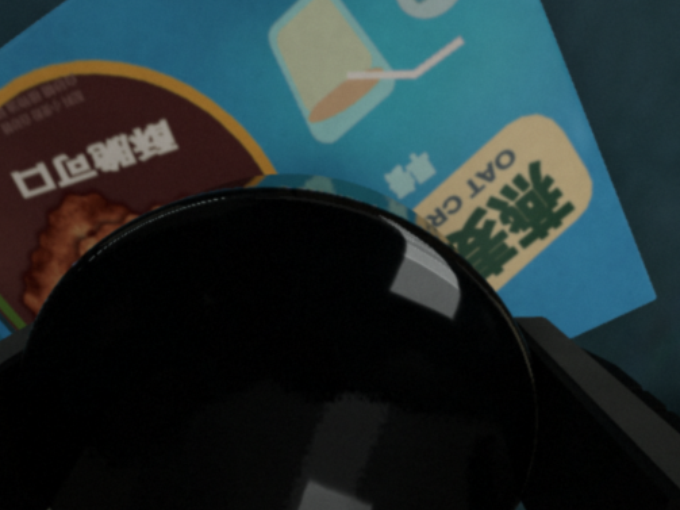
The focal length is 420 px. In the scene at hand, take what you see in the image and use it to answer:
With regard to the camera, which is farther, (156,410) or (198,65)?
(198,65)

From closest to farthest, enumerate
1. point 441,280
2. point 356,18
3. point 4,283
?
1. point 441,280
2. point 356,18
3. point 4,283

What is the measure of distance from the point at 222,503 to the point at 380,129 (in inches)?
3.29

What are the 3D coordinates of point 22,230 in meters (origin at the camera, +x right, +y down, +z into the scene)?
(-0.085, -0.006, 0.114)

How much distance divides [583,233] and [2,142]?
0.150 meters

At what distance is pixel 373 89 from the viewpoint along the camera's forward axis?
100 mm

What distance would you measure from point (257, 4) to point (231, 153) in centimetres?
3.4

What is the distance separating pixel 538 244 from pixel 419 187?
35 mm

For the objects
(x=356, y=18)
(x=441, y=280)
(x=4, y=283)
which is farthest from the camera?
(x=4, y=283)

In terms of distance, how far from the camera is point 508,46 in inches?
3.80

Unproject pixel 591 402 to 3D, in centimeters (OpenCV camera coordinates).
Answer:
(2.6, 1.5, 4.3)

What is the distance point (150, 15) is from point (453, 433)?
10.7 centimetres

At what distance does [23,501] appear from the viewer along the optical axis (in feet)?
0.175

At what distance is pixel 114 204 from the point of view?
0.365ft

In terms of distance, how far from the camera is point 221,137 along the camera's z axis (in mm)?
105

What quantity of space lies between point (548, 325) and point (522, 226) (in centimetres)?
5.4

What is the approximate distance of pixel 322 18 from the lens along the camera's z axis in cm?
9.7

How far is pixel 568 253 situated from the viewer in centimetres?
11.0

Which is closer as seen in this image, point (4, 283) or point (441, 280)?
point (441, 280)

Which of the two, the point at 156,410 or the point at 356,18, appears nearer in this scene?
the point at 156,410

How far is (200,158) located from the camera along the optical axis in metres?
0.107

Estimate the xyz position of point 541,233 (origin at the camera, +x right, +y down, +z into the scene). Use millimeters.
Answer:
(53, -6, 108)

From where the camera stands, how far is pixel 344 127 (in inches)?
4.06
